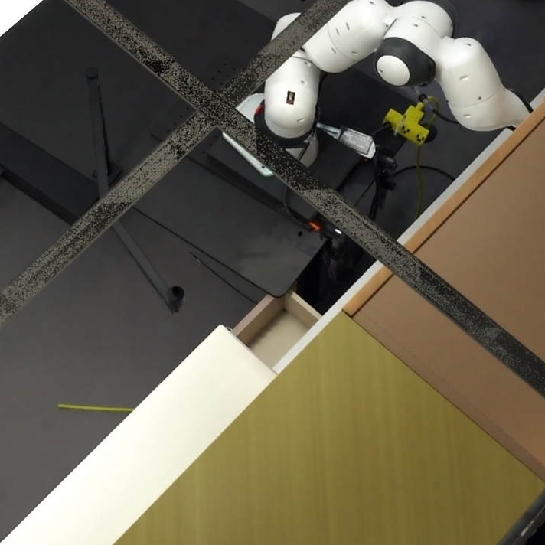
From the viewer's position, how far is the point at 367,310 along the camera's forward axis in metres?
1.968

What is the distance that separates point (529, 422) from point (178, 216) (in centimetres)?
166.2

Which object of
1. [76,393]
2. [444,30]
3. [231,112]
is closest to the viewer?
[231,112]

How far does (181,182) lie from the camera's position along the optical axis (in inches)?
137.35

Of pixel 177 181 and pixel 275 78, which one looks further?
pixel 177 181

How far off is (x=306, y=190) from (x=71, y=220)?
299.6 centimetres

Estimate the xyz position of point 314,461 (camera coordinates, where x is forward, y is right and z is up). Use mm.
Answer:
(1883, 53, -237)

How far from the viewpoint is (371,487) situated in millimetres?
1872

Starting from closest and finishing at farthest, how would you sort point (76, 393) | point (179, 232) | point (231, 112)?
1. point (231, 112)
2. point (179, 232)
3. point (76, 393)

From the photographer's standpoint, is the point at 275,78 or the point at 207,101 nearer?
the point at 207,101

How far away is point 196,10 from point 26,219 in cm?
96.8

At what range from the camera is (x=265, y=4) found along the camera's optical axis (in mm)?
4656

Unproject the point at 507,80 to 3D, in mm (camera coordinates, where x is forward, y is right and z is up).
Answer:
(4572, 714, 584)

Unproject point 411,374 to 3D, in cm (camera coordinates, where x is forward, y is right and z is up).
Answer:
(193.2, 17.9, -13.2)

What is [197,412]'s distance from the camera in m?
2.323

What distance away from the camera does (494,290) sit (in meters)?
1.984

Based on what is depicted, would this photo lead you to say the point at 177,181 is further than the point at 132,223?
No

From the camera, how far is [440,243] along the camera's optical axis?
2009 millimetres

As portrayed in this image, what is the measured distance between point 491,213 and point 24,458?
2327 millimetres

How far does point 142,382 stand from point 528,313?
2307 millimetres

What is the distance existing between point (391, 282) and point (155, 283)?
3.083ft

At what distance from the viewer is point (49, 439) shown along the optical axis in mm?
4086

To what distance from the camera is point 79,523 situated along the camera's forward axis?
2.249 metres
